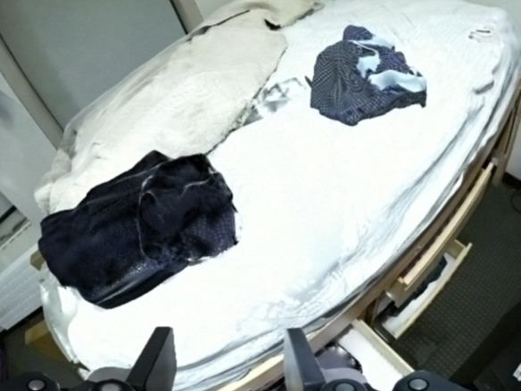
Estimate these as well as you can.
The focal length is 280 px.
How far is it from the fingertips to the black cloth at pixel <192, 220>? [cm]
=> 30.8 centimetres.
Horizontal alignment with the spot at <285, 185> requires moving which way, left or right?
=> Right.
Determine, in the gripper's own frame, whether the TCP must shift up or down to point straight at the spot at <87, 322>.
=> Down.
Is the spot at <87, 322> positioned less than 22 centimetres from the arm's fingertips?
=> No.
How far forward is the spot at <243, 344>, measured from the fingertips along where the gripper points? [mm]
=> 262 millimetres.
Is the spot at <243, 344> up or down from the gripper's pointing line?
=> Down.
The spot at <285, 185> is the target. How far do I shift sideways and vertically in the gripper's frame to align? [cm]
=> Right: 8.3 centimetres, up: 7.6 centimetres.
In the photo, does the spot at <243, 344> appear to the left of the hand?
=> No.
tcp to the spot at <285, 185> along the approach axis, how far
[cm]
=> 34.8 centimetres.
